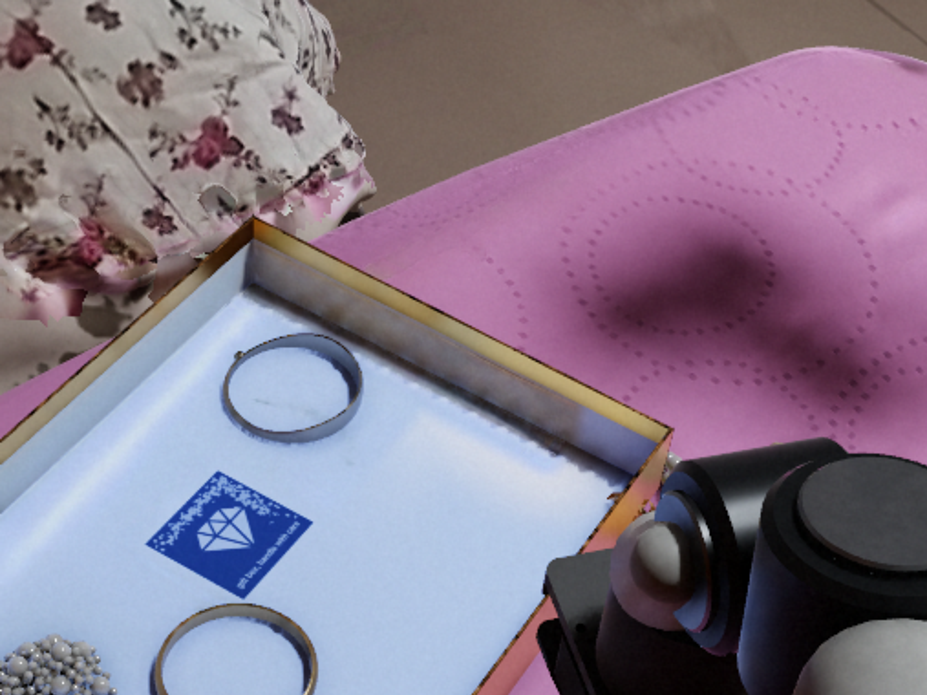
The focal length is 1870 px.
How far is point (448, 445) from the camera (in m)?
0.873
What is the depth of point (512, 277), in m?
0.962
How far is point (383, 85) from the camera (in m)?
1.997
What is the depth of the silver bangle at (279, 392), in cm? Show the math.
Actual span ≈ 6.5 cm
Edge pixels: (227, 406), (361, 372)
Span in the image = sqrt((361 - 227)^2 + (406 - 372)^2) = 138 px
Distance = focal length * actual span / span in the image = 1870 * 6.5 / 138 = 88.1 cm
